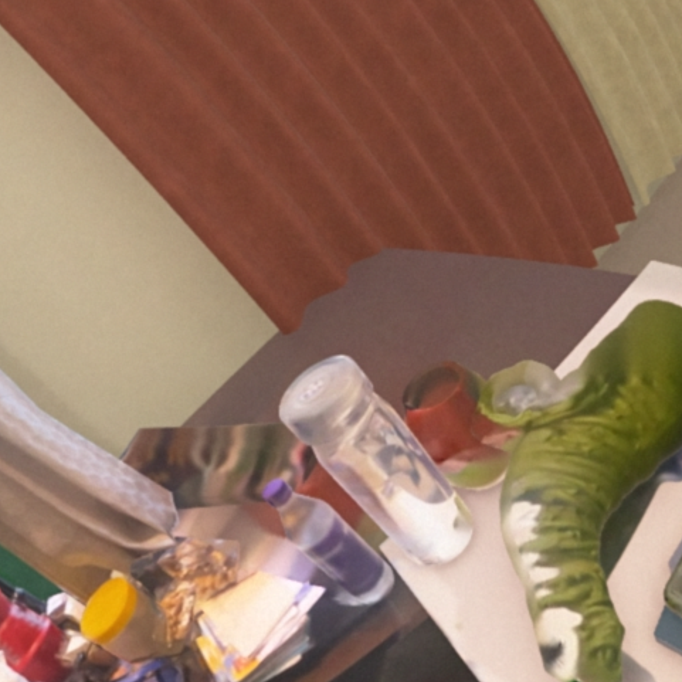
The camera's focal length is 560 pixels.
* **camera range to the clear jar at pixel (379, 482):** 49.2 centimeters.
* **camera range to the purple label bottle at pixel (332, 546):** 55.2 centimeters.
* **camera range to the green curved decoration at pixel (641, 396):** 43.6 centimeters.
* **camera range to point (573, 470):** 43.6 centimeters.
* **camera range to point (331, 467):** 49.3 centimeters.
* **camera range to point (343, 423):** 46.2 centimeters.
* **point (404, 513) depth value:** 51.3 centimeters.
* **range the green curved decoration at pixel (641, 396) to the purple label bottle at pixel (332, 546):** 34.0 centimeters.
